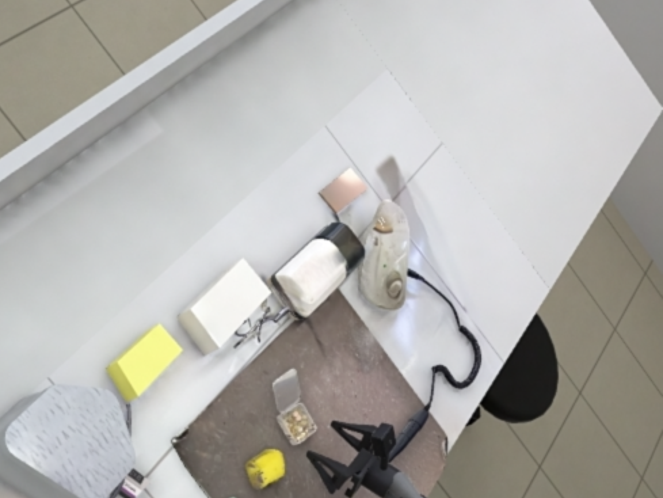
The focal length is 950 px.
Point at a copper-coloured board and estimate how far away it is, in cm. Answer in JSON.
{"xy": [342, 183], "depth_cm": 192.4}
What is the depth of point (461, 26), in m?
2.352
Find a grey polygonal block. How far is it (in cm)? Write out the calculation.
Location: (63, 470)
Opposite edges: (19, 491), (115, 395)
Span in the image = sqrt((115 - 19)^2 + (491 - 395)^2) = 136 px
Physical span ≈ 18.8 cm
Depth = focal length * physical span / span in the image = 950 * 18.8 / 136 = 131.3 cm
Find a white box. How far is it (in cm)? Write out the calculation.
Location: (233, 291)
Opposite edges: (206, 287), (241, 324)
Span in the image = sqrt((241 - 206)^2 + (324 - 287)^2) = 51 px
Physical span ≈ 8.6 cm
Depth = focal length * physical span / span in the image = 950 * 8.6 / 51 = 160.2 cm
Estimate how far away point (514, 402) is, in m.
2.514
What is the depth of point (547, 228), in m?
2.302
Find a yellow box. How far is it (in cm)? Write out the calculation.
Location: (126, 367)
Opposite edges: (116, 387), (172, 336)
Span in the image = sqrt((172 - 116)^2 + (387 - 336)^2) = 76 px
Physical span ≈ 12.2 cm
Depth = focal length * physical span / span in the image = 950 * 12.2 / 76 = 152.5 cm
